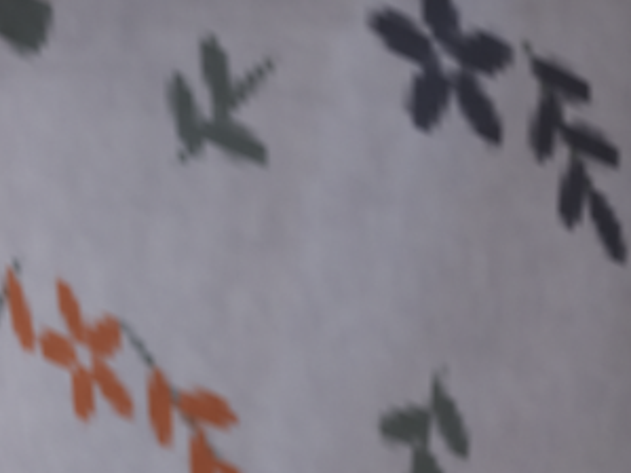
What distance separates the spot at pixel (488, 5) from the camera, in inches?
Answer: 2 in.
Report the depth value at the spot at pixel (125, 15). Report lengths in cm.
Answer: 5 cm.
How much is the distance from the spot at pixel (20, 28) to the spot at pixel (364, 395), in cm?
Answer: 2 cm.
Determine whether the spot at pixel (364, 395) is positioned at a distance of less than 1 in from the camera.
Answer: No.
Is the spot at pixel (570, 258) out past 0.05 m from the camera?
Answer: Yes.
